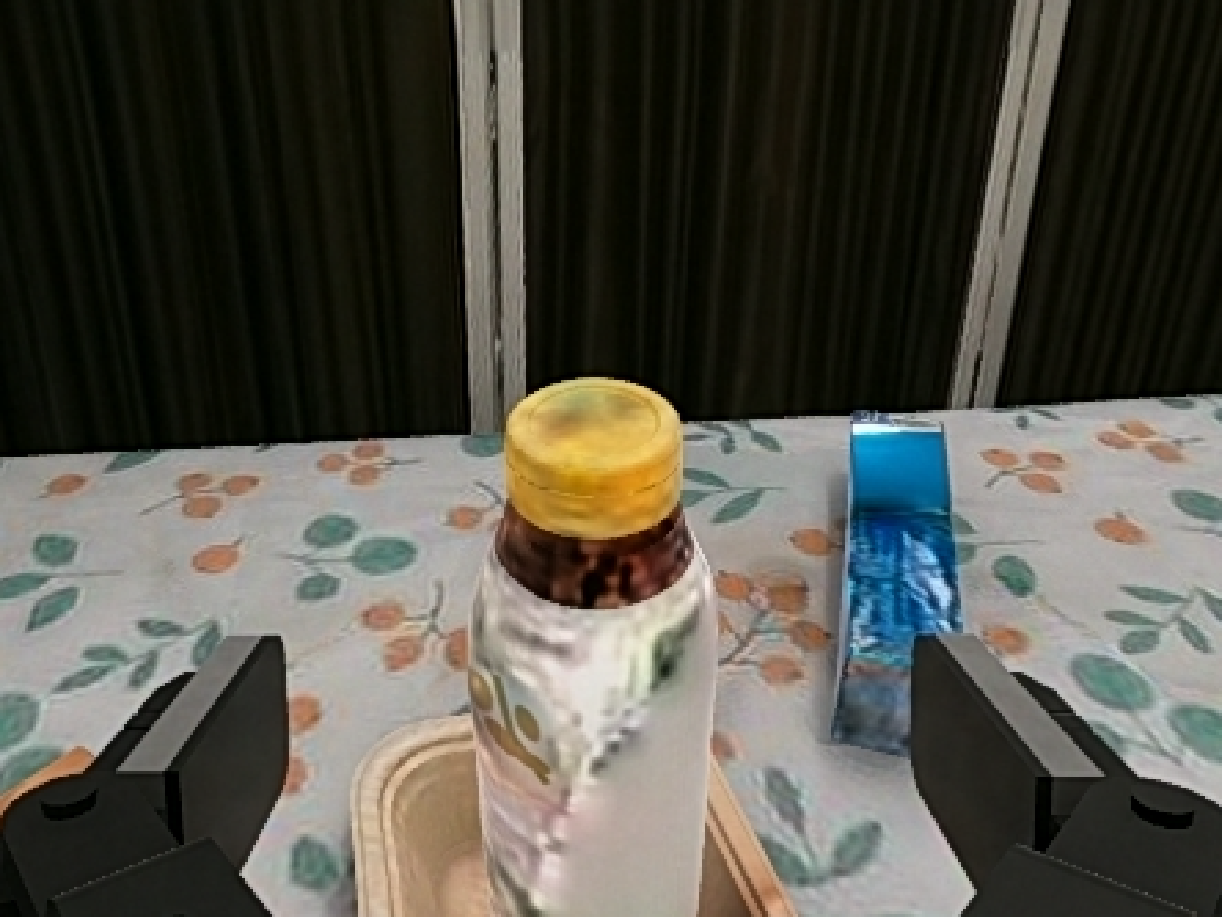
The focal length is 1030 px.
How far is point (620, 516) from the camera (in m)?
0.212
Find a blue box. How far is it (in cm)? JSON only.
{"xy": [906, 524], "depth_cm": 47.4}
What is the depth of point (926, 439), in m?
0.544
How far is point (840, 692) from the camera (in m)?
0.407
